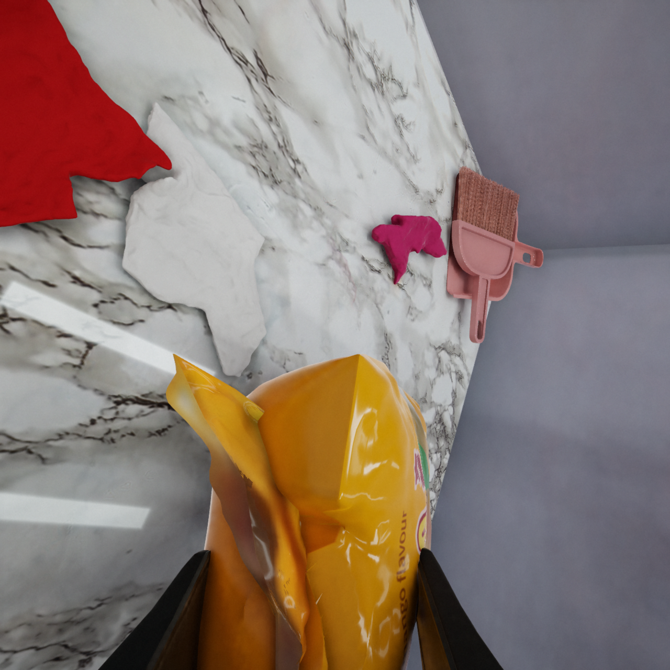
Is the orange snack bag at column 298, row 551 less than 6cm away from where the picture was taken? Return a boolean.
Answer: False
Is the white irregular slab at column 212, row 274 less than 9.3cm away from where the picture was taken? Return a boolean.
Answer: False
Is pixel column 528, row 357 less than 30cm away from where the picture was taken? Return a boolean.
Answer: False
